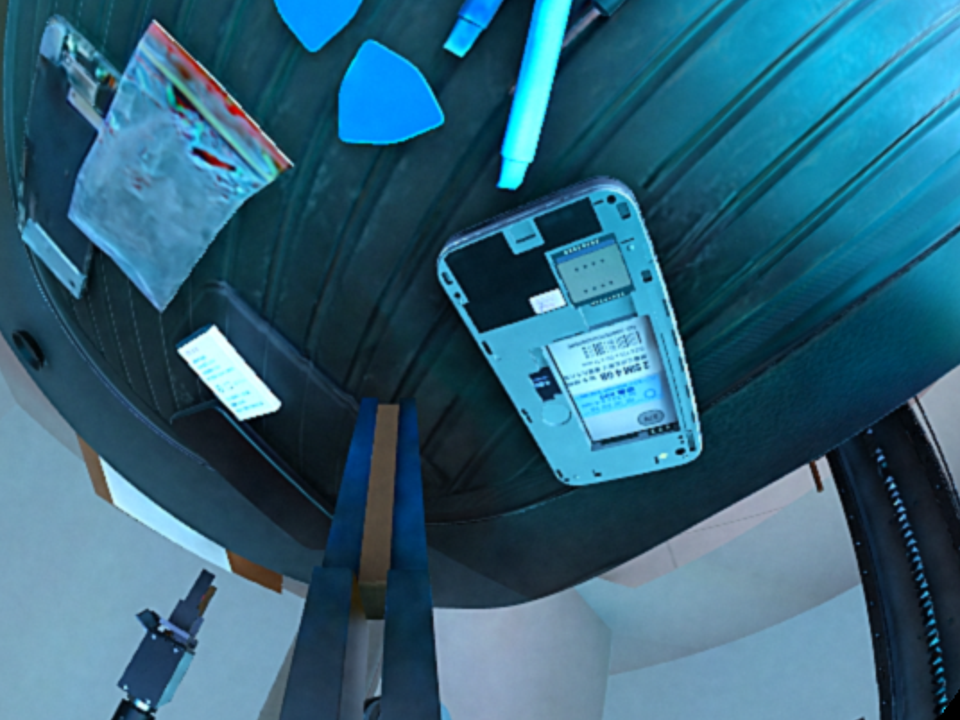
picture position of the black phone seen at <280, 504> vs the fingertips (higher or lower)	lower
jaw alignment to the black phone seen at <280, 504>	left 8.1 cm, down 15.1 cm
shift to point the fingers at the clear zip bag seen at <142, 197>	left 9.8 cm, up 4.4 cm
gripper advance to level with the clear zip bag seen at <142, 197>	6.8 cm
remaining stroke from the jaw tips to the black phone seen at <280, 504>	8.9 cm
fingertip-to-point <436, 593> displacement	right 1.9 cm, down 25.8 cm, forward 8.5 cm
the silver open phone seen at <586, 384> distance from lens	14.1 cm
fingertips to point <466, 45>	9.4 cm
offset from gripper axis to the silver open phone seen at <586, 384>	right 6.2 cm, down 1.3 cm
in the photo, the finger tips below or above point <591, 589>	above
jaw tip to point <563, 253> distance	6.2 cm
